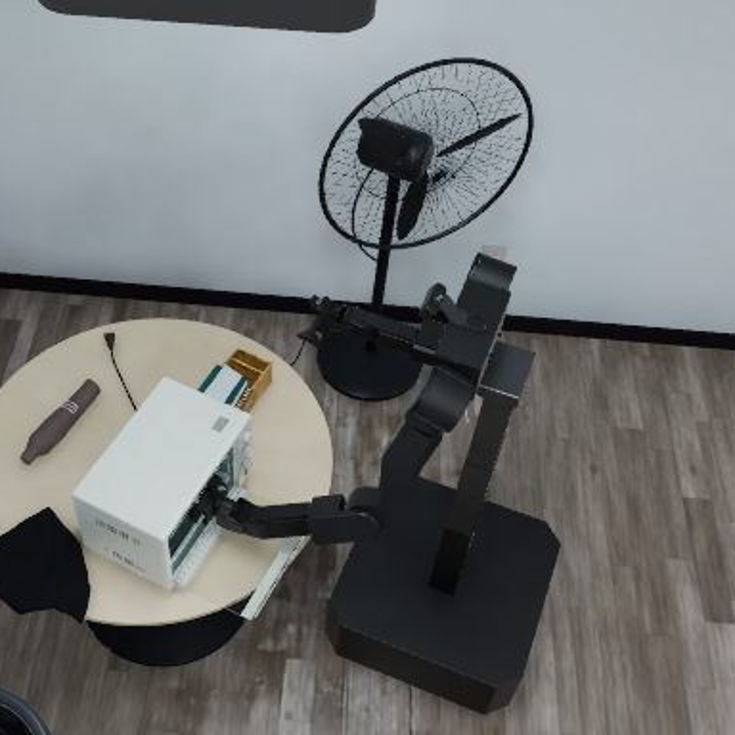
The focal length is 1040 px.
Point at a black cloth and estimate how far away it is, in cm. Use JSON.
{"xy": [27, 577], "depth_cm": 262.0}
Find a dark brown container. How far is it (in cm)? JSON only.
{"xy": [58, 431], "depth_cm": 287.8}
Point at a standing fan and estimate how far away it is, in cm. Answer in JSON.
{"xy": [385, 142], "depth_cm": 312.1}
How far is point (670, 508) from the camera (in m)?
3.67
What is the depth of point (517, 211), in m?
3.72
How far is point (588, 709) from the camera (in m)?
3.21
